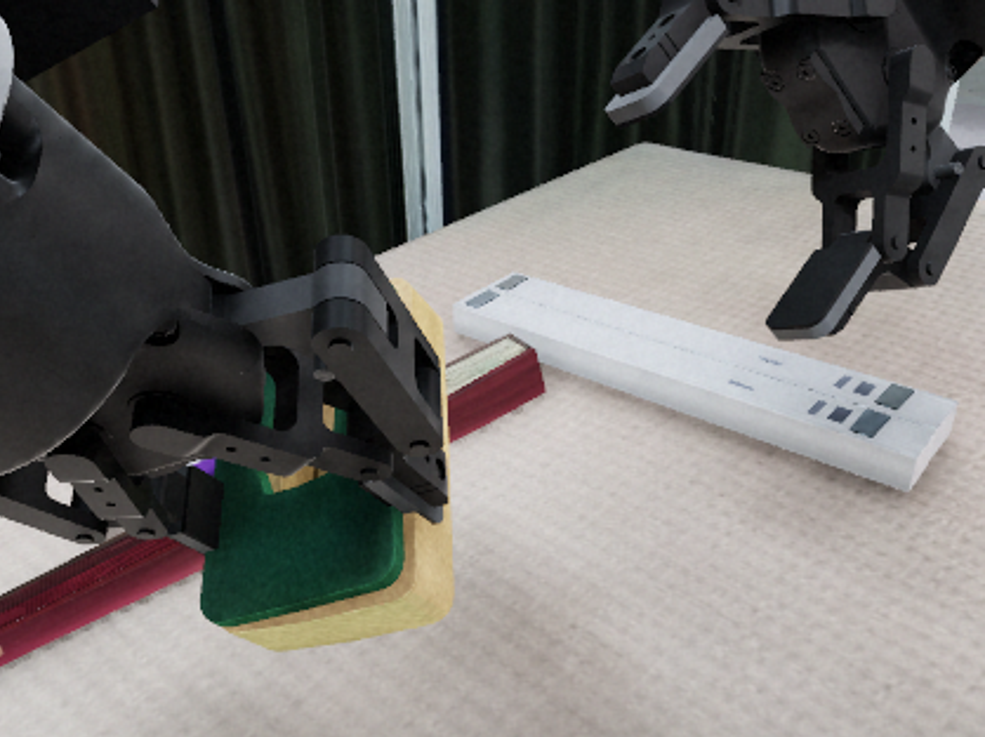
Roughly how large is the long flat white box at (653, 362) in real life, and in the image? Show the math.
Actual size ≈ 26.8 cm
Endpoints: (456, 303), (937, 448)
Size in pixels = √((937 - 456)² + (448 - 303)²) = 502 px
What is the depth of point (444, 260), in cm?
70.8
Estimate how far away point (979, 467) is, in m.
0.454
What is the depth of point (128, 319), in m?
0.182
